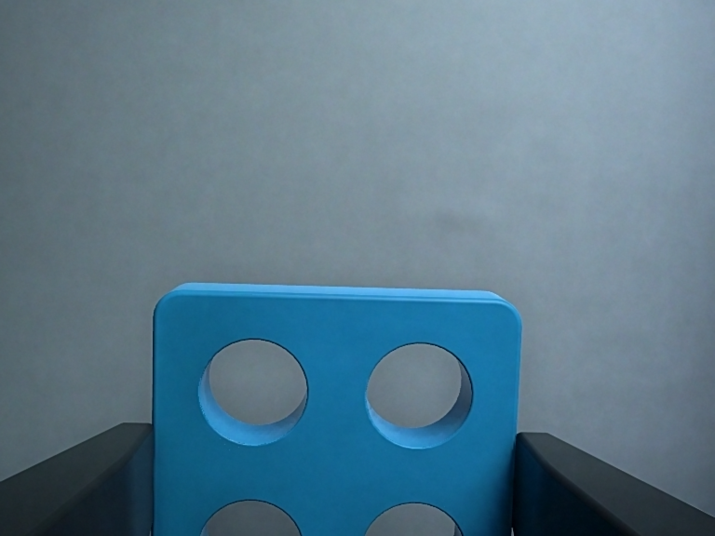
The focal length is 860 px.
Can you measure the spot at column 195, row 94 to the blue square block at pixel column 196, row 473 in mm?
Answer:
approx. 77 mm
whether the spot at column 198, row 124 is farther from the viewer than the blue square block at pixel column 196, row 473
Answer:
yep
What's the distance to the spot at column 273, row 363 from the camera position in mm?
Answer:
approx. 161 mm
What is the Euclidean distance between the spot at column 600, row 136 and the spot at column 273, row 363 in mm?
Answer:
approx. 74 mm
